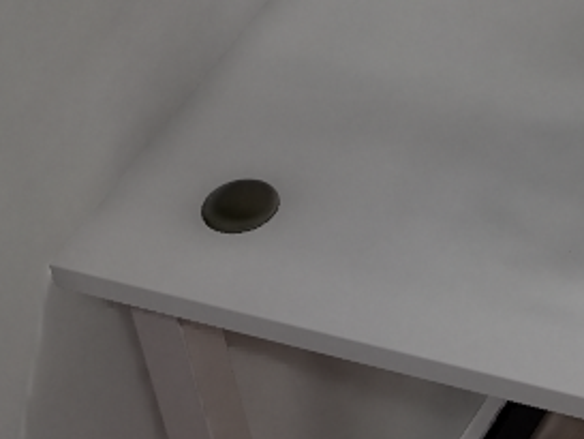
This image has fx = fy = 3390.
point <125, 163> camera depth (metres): 2.78
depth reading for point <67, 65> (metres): 2.68
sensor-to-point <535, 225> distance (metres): 2.64
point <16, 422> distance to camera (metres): 2.71
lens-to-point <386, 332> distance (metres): 2.58
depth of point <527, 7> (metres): 2.85
